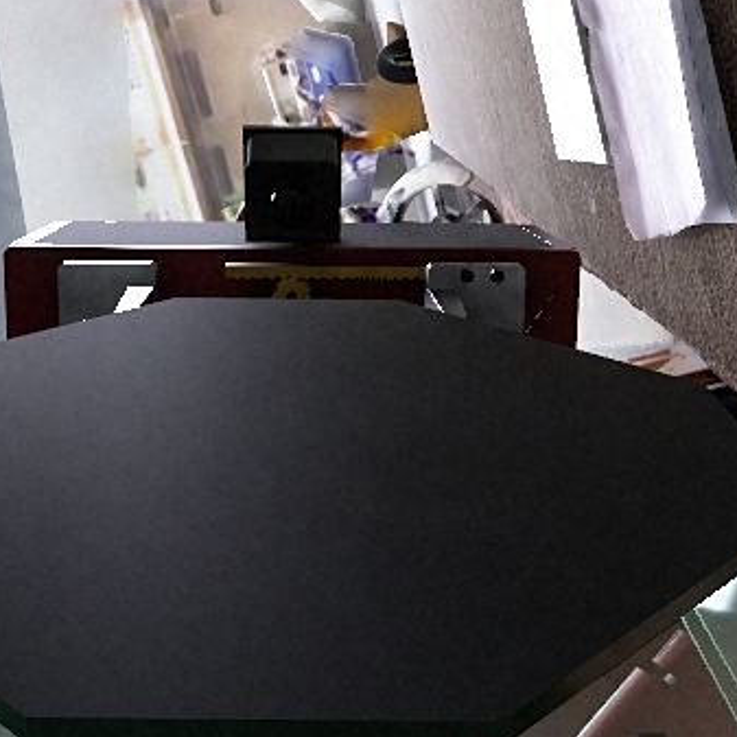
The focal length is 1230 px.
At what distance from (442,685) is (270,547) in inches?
1.39

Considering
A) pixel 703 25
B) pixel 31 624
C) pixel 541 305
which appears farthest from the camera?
pixel 703 25

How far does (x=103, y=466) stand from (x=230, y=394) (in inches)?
1.35

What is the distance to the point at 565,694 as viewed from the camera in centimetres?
13.4

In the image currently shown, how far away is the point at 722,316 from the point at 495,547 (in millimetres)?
369

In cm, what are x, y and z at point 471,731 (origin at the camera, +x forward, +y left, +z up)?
(12.5, -1.0, -3.6)

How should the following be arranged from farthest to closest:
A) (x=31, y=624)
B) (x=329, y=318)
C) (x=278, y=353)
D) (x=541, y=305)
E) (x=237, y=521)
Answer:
(x=541, y=305) > (x=329, y=318) > (x=278, y=353) > (x=237, y=521) > (x=31, y=624)

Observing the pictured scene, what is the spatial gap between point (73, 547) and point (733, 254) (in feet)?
1.184

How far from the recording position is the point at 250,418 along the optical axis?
0.198 m

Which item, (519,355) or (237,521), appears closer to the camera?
(237,521)

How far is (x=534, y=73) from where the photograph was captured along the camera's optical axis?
820 millimetres

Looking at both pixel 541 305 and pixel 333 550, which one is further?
pixel 541 305

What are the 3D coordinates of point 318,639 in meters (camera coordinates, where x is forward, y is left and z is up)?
(0.138, 0.006, -0.030)

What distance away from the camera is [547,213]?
3.045 ft

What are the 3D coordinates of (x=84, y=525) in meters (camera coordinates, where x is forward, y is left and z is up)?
(0.161, 0.037, -0.021)

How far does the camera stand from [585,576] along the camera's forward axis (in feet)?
0.503

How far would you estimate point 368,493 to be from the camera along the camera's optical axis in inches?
6.83

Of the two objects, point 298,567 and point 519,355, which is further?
point 519,355

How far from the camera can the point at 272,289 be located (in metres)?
0.342

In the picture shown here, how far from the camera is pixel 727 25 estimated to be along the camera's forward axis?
0.404 meters

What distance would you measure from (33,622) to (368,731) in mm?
41

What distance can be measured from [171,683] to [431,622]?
0.031m

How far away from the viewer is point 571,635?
140 mm
